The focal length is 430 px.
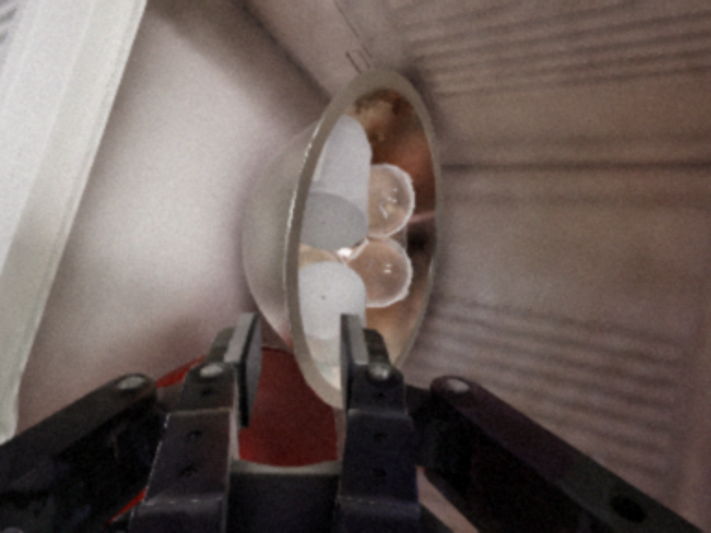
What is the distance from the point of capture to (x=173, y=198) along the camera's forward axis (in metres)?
0.206

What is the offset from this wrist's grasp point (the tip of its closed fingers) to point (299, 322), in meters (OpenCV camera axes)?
(-0.005, -0.001, 0.036)

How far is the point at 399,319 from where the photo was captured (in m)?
0.326

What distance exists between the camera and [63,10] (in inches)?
5.45

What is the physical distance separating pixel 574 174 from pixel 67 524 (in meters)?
0.352

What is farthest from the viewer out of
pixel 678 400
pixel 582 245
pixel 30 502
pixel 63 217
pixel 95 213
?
pixel 582 245

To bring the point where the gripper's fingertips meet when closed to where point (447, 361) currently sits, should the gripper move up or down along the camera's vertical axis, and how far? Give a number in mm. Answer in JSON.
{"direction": "down", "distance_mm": 47}

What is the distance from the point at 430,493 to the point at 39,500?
30.5 cm

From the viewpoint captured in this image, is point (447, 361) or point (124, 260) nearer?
point (124, 260)

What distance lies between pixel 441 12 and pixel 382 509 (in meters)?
0.229

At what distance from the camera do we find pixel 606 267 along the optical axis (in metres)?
0.316

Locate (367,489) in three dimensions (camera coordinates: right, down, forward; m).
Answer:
(0.002, 0.034, 0.067)

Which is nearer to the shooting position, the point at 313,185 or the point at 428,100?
the point at 313,185

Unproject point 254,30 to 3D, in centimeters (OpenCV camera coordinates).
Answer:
(-5.8, -13.4, 24.0)

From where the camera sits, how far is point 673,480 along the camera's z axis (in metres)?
0.275

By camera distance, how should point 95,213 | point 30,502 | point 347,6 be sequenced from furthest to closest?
point 347,6 > point 95,213 > point 30,502

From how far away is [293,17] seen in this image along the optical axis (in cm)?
23.4

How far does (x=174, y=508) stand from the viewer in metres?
0.057

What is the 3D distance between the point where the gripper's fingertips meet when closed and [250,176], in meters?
0.135

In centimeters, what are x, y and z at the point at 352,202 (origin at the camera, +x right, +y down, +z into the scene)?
(-0.2, -2.9, 19.7)

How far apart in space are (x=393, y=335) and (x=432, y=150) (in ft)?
0.437

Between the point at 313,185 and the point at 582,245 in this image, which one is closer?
the point at 313,185

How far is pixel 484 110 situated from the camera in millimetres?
300

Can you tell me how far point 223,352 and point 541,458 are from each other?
0.084m

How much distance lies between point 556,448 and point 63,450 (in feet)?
0.307

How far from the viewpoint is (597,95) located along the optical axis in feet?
0.868

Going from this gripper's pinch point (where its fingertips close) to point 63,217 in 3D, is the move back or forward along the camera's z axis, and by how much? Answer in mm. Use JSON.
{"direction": "back", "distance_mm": 25}
